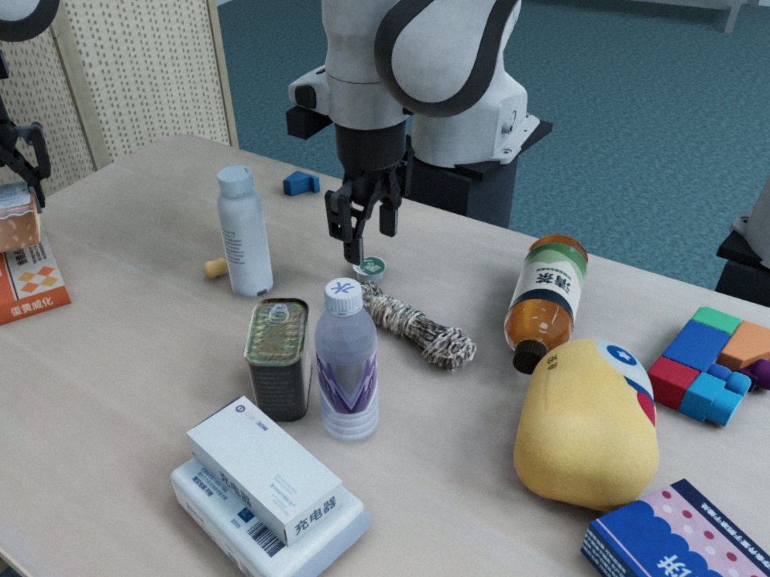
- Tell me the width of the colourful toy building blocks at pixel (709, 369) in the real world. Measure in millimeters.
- ~84 mm
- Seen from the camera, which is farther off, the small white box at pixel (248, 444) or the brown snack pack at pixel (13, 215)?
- the brown snack pack
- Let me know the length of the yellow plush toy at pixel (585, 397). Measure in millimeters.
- ~148 mm
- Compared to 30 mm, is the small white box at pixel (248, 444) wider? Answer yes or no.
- yes
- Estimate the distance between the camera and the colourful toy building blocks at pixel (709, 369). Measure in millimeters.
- ~658 mm
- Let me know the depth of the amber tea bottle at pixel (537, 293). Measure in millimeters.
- ~699 mm
